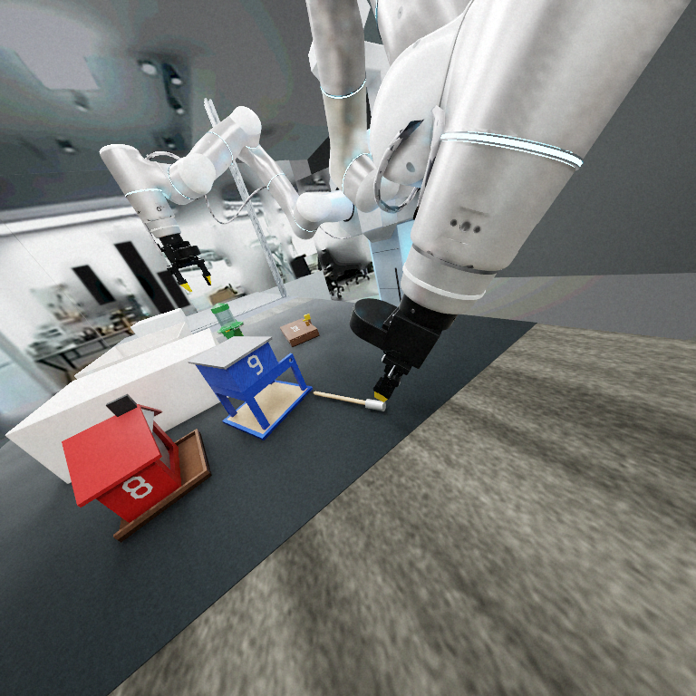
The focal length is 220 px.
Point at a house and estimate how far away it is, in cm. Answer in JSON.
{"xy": [122, 479], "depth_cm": 29.2}
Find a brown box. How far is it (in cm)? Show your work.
Location: (294, 334)
Endpoints: (286, 337), (312, 325)
Span in pixels = √((312 - 286)² + (337 - 325)²) = 29 px
Real span ≈ 11.6 cm
Distance = focal length · real span / span in pixels = 220 · 11.6 / 29 = 88.0 cm
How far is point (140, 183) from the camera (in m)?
0.663
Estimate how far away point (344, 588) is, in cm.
21.0
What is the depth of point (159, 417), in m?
0.514
